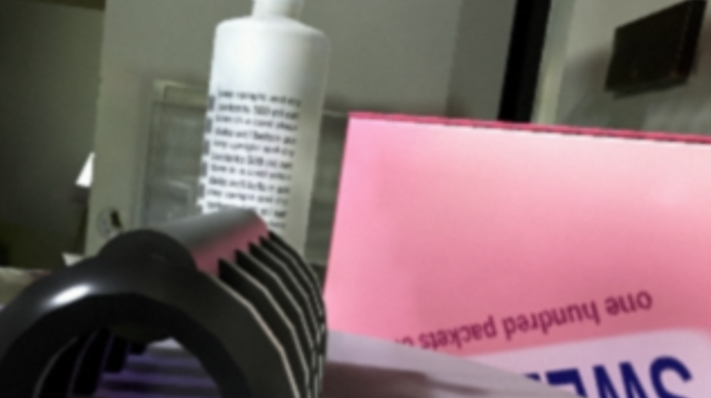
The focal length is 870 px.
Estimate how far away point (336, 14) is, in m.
1.81
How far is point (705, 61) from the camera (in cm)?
66.5
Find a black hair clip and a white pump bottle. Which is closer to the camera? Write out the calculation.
Black hair clip: at (176, 268), depth ~ 5.1 cm
White pump bottle: at (273, 79), depth ~ 55.9 cm
Depths: 5.1 < 55.9
Closer: black hair clip
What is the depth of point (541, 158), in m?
0.20
